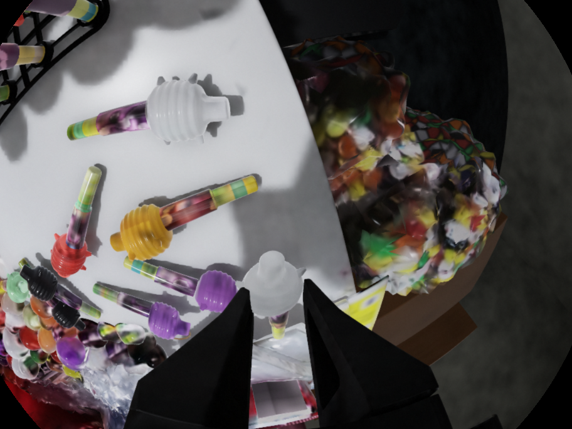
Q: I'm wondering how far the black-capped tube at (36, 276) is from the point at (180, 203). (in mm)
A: About 144 millimeters.
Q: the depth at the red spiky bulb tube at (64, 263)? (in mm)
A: About 82 millimeters.
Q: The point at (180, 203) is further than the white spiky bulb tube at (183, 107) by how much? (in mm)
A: About 35 millimeters.
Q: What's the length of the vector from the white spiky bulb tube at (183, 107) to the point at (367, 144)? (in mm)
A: About 297 millimeters.
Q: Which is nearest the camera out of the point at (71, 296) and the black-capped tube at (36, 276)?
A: The black-capped tube at (36, 276).
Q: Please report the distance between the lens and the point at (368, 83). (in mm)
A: About 257 millimeters.
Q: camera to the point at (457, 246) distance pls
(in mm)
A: About 357 millimeters.
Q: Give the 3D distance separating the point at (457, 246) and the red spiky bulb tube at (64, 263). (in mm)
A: About 553 millimeters.
